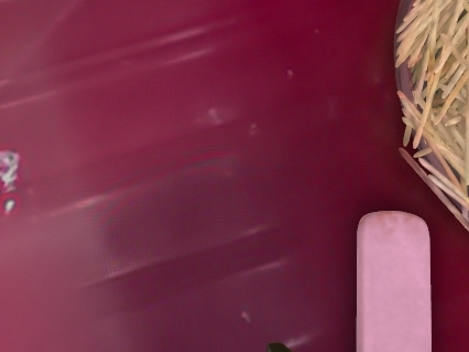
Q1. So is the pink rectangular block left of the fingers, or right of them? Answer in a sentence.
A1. To line up with the pink rectangular block, the gripper must shift right.

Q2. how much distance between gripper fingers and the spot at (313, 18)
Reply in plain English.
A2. Straight-line range from the fingertips to the spot at (313, 18): 14.7 centimetres.

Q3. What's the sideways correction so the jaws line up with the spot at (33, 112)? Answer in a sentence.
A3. Measured left/right from the fingertips, the spot at (33, 112) sits 4.2 centimetres to the left.

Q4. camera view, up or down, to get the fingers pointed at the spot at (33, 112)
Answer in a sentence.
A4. For the jaws to point directly at the spot at (33, 112), the camera frame direction is up.

